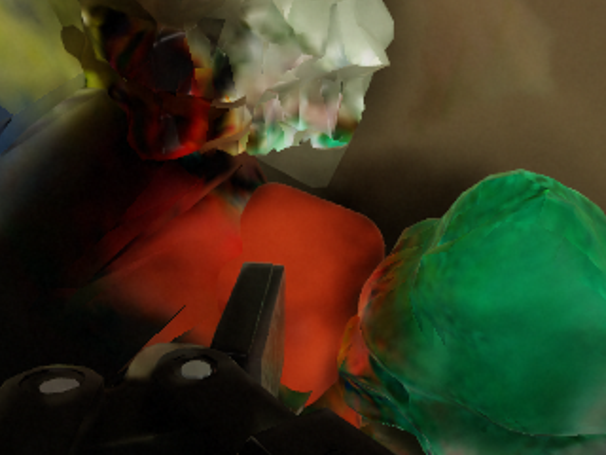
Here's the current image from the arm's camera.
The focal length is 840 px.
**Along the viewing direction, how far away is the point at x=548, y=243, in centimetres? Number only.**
14

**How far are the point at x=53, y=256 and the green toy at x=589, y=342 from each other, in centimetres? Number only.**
10

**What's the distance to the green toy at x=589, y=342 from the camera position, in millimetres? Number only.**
146

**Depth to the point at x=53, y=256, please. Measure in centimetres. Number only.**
16

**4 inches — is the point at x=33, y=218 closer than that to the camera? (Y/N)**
N

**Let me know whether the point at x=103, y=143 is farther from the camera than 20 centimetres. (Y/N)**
N

